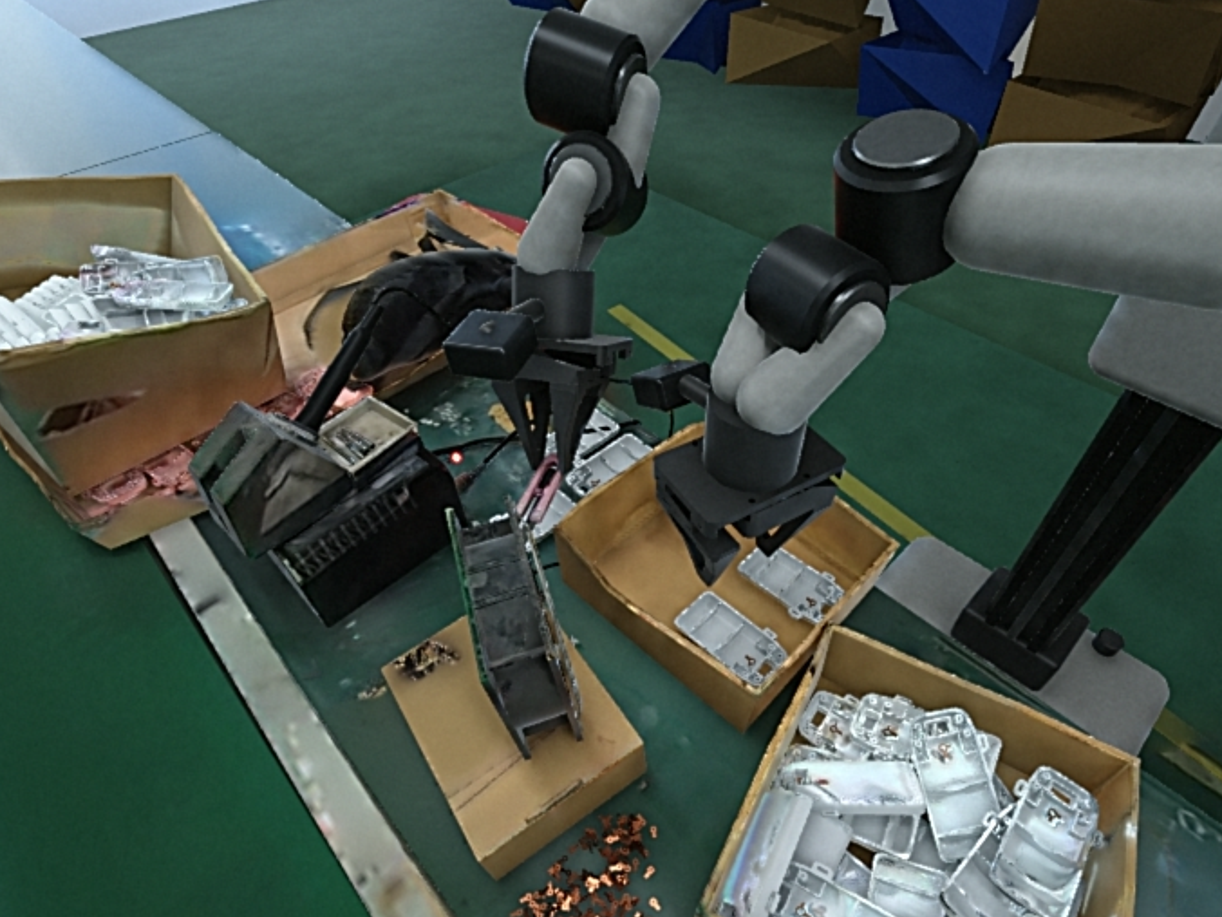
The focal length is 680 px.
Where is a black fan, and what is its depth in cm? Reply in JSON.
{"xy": [488, 574], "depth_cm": 38.0}
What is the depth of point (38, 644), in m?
0.56
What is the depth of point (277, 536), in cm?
50.6
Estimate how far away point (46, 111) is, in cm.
135.8
